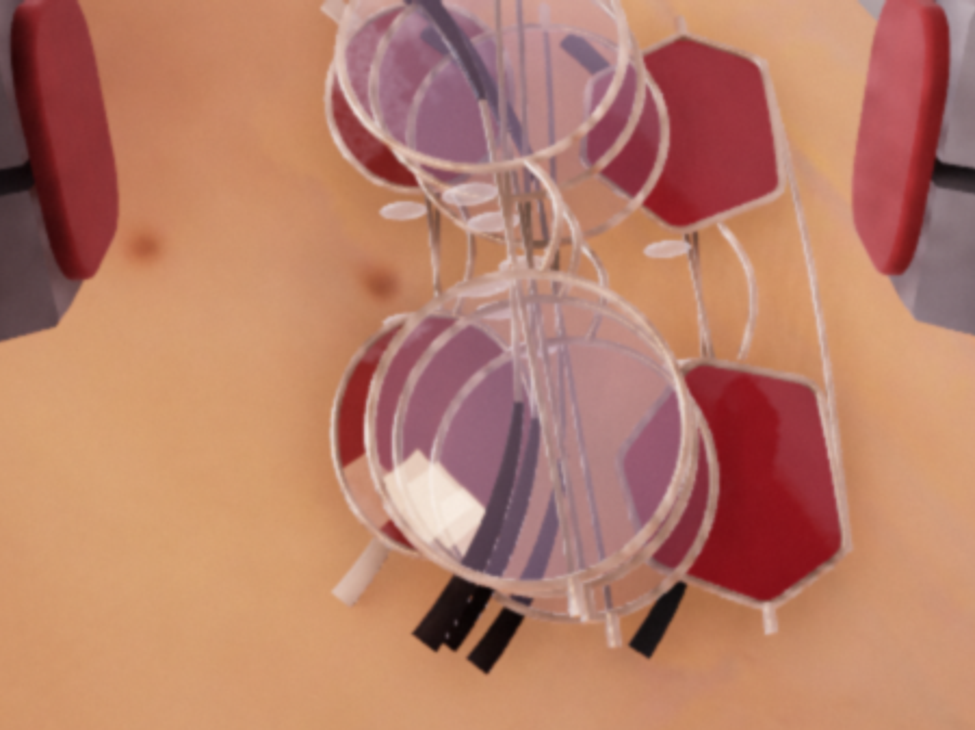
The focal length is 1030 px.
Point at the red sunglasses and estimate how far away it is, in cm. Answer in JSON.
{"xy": [765, 481], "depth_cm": 19.2}
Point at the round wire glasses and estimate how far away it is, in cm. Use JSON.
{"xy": [514, 473], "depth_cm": 15.6}
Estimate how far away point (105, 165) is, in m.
0.133
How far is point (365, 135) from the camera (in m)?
0.208
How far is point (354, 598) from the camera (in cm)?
19.3
